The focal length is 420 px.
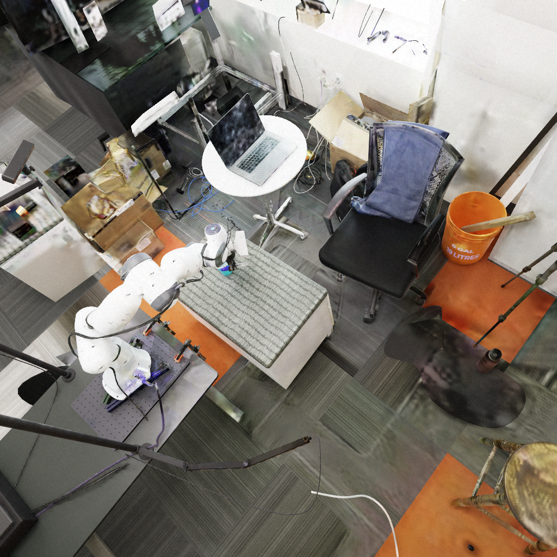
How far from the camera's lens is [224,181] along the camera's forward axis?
229.7 cm

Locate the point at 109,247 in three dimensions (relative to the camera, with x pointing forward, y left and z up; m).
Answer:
(2.906, 1.175, 0.213)

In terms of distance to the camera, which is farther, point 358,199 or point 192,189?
point 192,189

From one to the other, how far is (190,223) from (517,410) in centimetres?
240.6

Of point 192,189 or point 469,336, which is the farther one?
point 192,189

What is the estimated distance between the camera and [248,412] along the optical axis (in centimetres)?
243.9

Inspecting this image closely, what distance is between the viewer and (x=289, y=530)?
84.06 inches

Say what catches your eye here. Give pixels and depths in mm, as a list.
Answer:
- large carton [119, 212]: 2791 mm
- laptop [261, 159]: 2316 mm
- bucket [475, 235]: 2304 mm
- office chair [363, 252]: 2202 mm
- round table [214, 173]: 2335 mm
- stool [539, 477]: 1569 mm

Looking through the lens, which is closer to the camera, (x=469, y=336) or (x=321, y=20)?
(x=469, y=336)

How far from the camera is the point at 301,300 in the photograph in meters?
2.058

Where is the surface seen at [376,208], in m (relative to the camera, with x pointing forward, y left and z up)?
(2.257, -0.529, 0.380)

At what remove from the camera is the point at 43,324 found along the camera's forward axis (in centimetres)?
295.4

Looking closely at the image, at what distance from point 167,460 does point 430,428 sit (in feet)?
4.621

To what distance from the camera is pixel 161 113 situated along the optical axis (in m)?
2.559

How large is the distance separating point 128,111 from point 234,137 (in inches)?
54.83

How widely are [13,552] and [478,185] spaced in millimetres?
2933

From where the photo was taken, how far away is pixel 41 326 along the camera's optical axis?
2951mm

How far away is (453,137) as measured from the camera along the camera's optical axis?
246.7 centimetres
